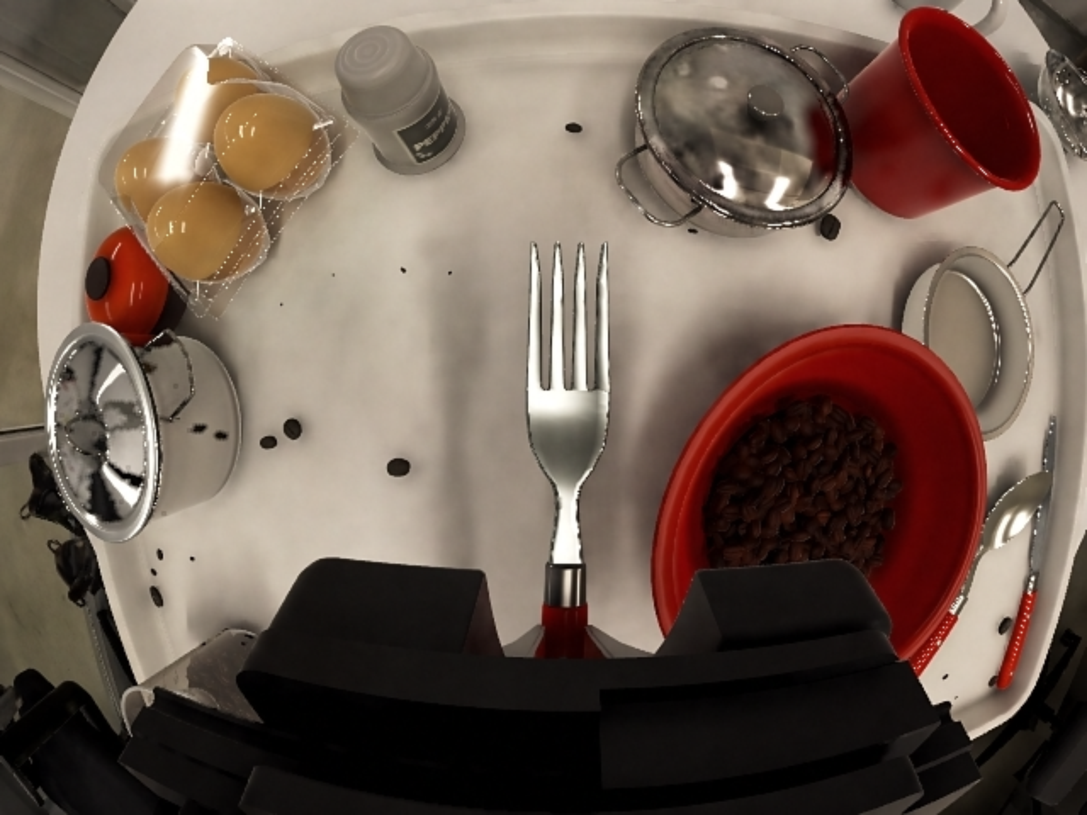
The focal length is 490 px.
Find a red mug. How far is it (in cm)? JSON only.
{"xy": [936, 99], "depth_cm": 16.4}
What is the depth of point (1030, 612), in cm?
20.3
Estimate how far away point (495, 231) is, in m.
0.206
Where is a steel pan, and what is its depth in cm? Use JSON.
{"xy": [943, 314], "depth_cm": 19.9}
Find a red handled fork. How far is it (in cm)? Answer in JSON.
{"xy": [580, 425], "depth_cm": 14.3}
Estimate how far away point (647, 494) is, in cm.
21.4
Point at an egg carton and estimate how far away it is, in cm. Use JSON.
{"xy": [225, 163], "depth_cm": 13.9}
